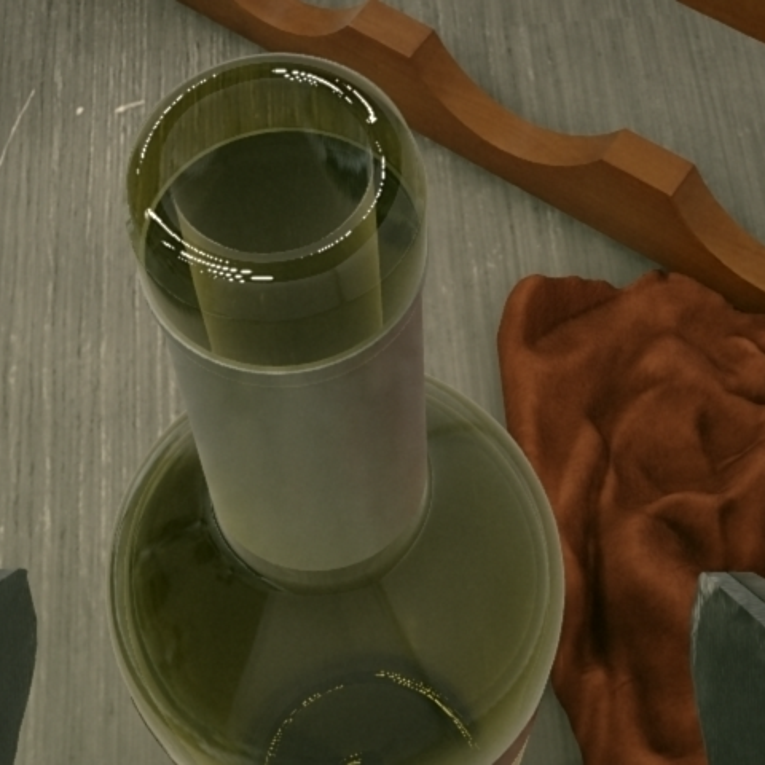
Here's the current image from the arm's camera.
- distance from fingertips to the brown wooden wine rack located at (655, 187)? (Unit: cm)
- about 30.4 centimeters
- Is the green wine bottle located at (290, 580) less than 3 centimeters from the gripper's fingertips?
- no
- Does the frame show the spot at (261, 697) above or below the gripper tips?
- below
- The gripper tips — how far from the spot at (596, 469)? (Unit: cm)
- about 26.8 centimeters
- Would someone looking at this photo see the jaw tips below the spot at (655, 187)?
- yes
